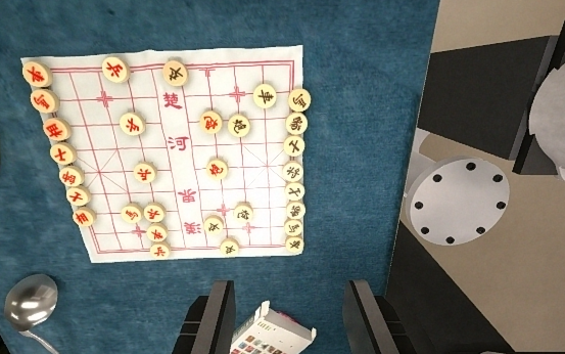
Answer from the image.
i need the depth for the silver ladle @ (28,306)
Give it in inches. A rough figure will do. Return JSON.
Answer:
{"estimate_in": 13}
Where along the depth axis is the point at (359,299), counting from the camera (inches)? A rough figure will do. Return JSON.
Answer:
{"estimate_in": 4}
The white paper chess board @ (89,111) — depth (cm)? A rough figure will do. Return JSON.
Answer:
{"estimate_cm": 28}
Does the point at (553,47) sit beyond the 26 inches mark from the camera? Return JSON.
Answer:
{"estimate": false}
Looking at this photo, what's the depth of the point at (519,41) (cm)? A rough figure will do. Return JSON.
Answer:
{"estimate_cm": 30}
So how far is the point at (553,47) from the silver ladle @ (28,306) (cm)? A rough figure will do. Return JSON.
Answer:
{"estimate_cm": 71}
